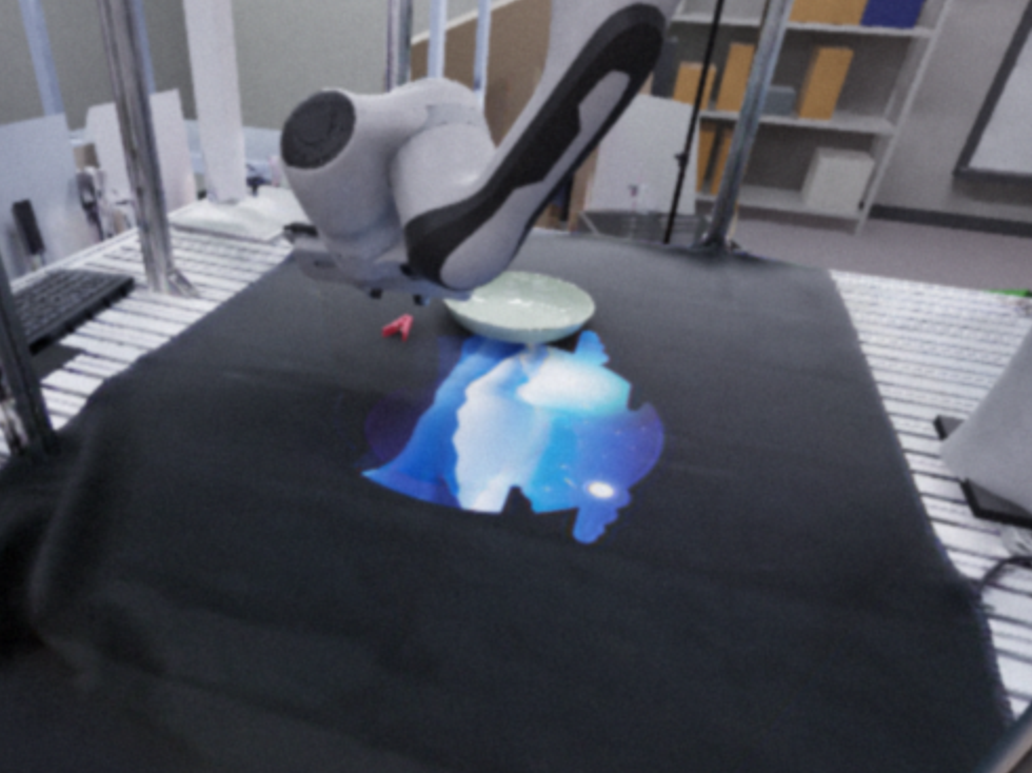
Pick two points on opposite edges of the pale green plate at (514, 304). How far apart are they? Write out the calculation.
True span ≈ 19.4 cm
Opposite edges: (447, 307), (593, 307)
Apparent span = 593 − 447 = 146 px
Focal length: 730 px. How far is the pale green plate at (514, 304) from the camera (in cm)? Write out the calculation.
Distance = focal length × true span / apparent span = 730 × 19.4 / 146 = 97.0 cm
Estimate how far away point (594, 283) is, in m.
1.103
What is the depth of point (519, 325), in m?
0.958
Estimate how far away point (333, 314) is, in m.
0.968
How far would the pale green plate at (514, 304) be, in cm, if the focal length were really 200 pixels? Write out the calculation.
Distance = focal length × true span / apparent span = 200 × 19.4 / 146 = 26.6 cm
